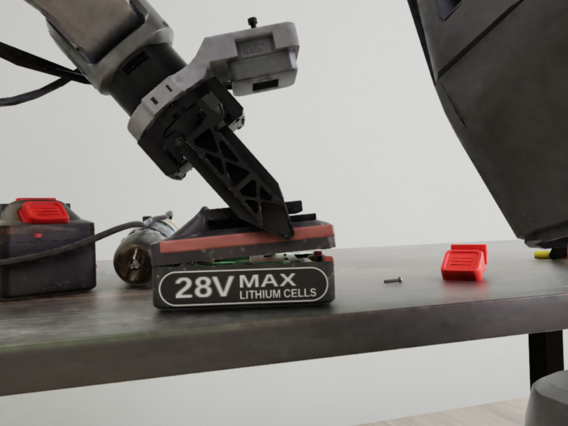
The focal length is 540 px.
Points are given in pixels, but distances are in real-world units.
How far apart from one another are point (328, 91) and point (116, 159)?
826 millimetres

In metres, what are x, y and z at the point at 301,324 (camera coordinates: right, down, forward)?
(0.009, 0.058, 0.279)

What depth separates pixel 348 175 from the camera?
81.40 inches

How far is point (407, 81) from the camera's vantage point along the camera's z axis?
2.155 metres

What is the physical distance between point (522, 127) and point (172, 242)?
18.7 centimetres

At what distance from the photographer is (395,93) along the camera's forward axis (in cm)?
213.7

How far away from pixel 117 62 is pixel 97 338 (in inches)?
6.28

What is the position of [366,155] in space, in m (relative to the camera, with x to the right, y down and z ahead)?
(0.324, -0.225, 2.093)

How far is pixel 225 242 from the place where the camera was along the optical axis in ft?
0.989

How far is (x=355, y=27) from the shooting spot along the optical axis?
2088mm

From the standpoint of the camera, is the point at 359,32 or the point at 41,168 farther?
the point at 359,32

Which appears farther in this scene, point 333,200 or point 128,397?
point 333,200

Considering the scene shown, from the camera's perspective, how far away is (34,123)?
1728 millimetres

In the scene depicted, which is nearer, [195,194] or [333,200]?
[195,194]

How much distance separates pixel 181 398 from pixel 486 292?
5.555 feet

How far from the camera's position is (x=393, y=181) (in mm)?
2127

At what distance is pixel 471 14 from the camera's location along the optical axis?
0.690ft
